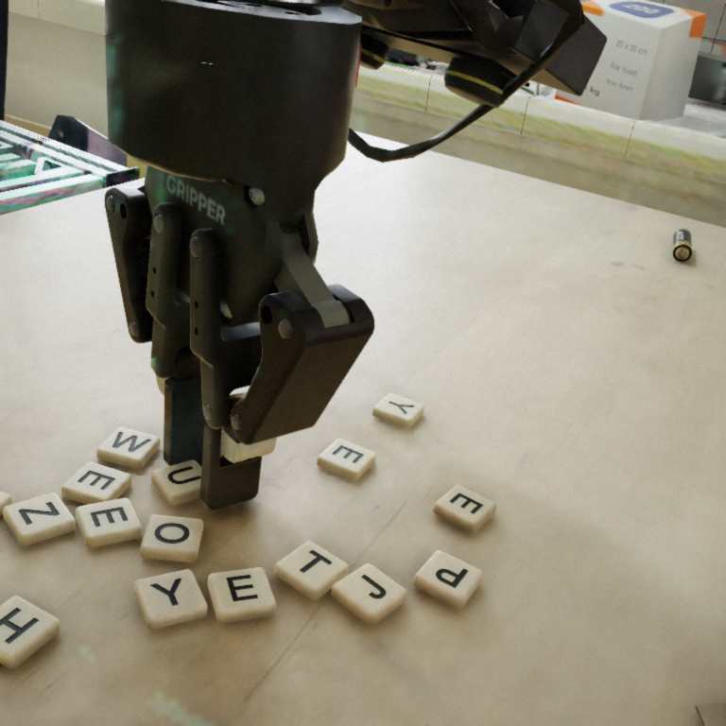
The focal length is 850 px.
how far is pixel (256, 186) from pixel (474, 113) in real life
8.9 cm

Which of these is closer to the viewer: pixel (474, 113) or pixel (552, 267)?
pixel (474, 113)

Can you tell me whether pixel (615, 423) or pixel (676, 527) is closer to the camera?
pixel (676, 527)

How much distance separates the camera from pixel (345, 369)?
26.3 cm

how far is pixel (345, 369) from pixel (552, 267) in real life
38.5 cm

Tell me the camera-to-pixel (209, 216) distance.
26.9 cm

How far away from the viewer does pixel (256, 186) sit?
24.3 cm

